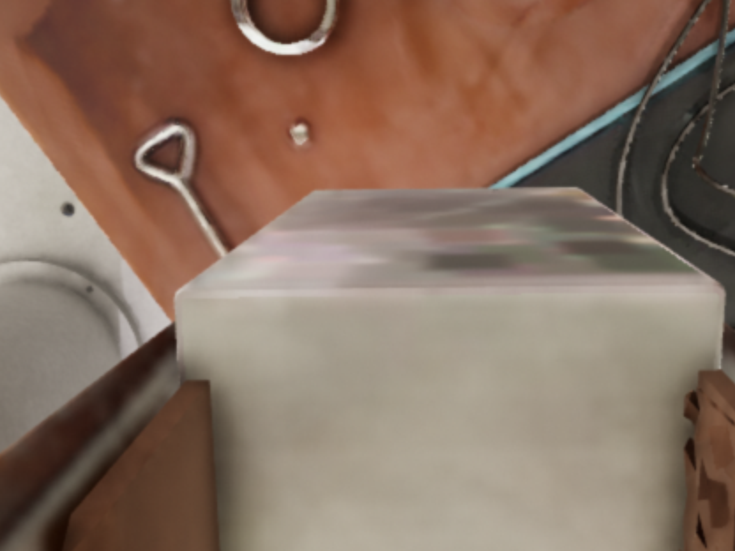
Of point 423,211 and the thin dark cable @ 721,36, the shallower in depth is point 423,211.
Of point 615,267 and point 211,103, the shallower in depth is point 615,267.
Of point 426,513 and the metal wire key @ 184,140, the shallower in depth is point 426,513.
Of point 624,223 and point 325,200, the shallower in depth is point 624,223.
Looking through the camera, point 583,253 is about 8.3 cm away.
